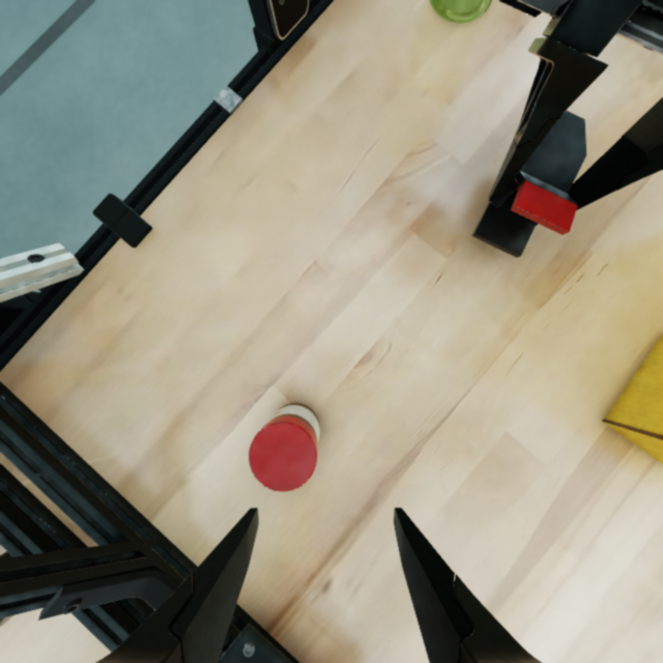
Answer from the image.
The gap between the jaw tips and the jar located at (296, 436) is about two inches.
In the left-right direction, the spot at pixel (653, 224) is displaced from the claw by twelve inches to the right.
The spot at pixel (63, 324) lies ahead of the gripper tips, along the gripper axis, by four inches.
Getting the fingertips onto the spot at pixel (570, 214) requires moving six inches to the right, six inches up and two inches forward.
Measured left/right from the fingertips, the spot at pixel (63, 324) sits ten inches to the left.
In the end effector's frame, the spot at pixel (63, 324)'s up/down displacement from the approach line is four inches up.
The picture puts the spot at pixel (653, 224) at a depth of eight inches.
